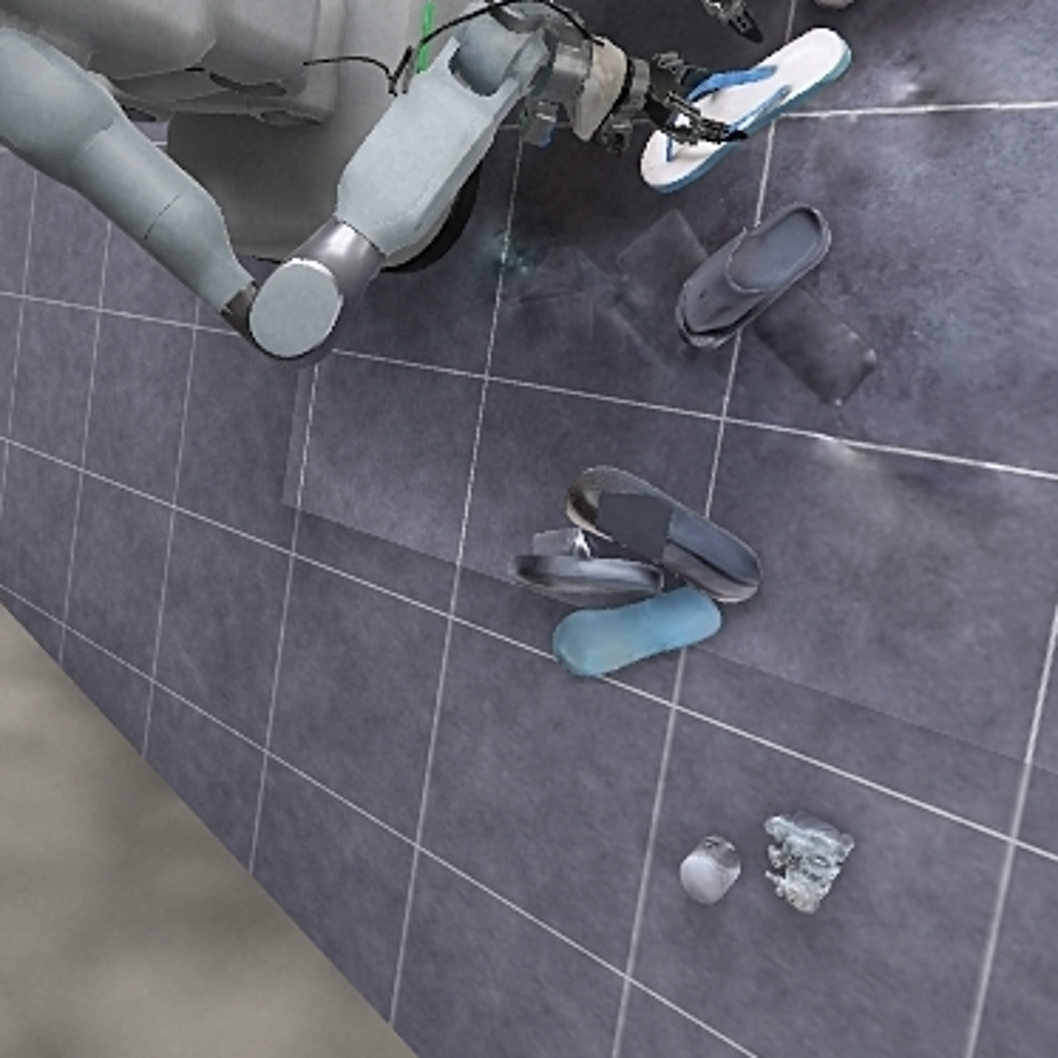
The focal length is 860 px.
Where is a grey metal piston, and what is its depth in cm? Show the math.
Pixel: (716, 875)
Opposite edges: (688, 893), (733, 848)
Size in the image = √((733 − 688)² + (893 − 848)²) = 64 px
Real size ≈ 8.4 cm
Distance from the camera = focal length × real size / size in the image = 860 × 8.4 / 64 = 112.9 cm
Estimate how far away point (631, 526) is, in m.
1.175
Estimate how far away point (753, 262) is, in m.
1.144
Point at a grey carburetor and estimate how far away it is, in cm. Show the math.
Pixel: (818, 843)
Opposite edges: (777, 888), (816, 817)
Size in the image = √((816 − 777)² + (888 − 817)²) = 81 px
Real size ≈ 9.7 cm
Distance from the camera = focal length × real size / size in the image = 860 × 9.7 / 81 = 103.0 cm
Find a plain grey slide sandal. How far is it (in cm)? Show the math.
Pixel: (764, 268)
Opposite edges: (678, 332), (819, 214)
Size in the image = √((819 − 678)² + (332 − 214)²) = 184 px
Real size ≈ 23.3 cm
Distance from the camera = focal length × real size / size in the image = 860 × 23.3 / 184 = 108.9 cm
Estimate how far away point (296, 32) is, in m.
1.028
